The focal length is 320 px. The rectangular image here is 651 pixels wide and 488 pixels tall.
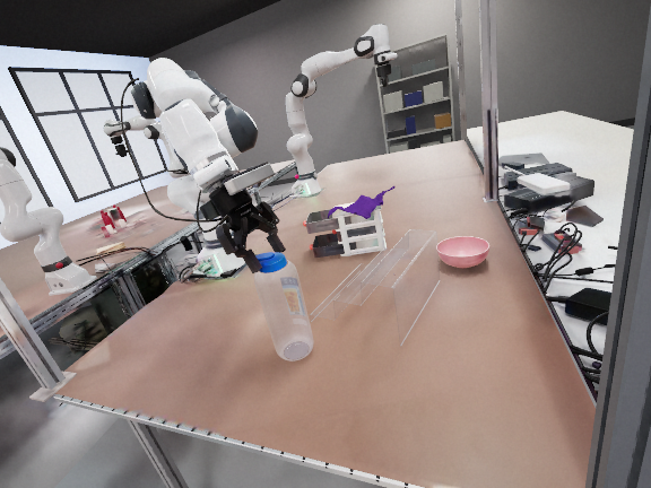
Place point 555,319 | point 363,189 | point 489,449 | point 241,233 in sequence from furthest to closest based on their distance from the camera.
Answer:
point 363,189
point 555,319
point 241,233
point 489,449

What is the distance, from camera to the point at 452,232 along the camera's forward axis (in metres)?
1.20

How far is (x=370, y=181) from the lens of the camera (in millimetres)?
2150

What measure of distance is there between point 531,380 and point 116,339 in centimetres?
106.8

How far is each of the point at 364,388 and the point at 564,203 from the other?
106.8cm

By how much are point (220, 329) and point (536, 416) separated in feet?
2.37

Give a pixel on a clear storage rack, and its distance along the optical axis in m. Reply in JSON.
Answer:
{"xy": [406, 280], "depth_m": 0.715}

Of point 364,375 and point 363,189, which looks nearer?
point 364,375

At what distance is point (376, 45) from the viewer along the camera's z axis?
1691 mm

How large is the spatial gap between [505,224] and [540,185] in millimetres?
218

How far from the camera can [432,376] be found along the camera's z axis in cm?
63.1

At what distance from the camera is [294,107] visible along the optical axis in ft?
6.40

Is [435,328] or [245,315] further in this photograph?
[245,315]

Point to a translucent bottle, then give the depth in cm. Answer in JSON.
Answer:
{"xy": [293, 312], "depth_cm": 67.4}

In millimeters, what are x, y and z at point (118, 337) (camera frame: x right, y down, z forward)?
(-663, 296, 961)

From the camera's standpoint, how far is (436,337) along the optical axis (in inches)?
28.55

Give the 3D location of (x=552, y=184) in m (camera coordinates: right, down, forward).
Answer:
(0.780, -0.208, 1.223)

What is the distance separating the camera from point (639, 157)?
26.8 centimetres

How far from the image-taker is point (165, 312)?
105.2cm

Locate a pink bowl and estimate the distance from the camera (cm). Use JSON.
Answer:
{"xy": [463, 249], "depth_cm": 101.8}

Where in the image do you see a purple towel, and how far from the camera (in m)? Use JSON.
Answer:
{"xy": [366, 203], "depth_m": 1.111}

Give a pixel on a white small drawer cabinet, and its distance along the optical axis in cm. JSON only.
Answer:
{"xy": [364, 236], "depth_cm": 114.7}
